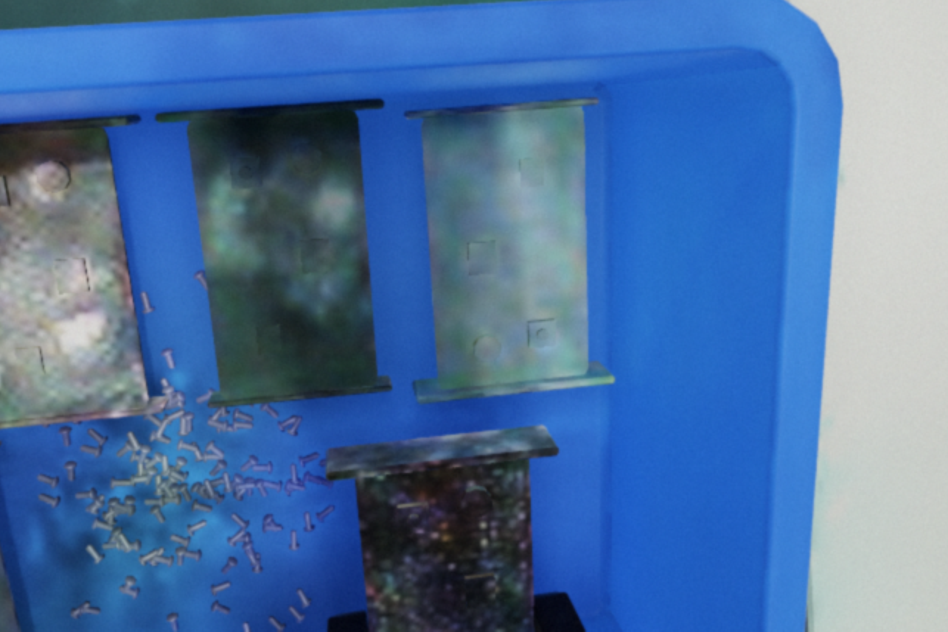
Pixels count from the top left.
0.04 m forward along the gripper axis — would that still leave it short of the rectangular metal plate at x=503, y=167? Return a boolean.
False
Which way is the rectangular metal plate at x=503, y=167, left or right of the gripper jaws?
right
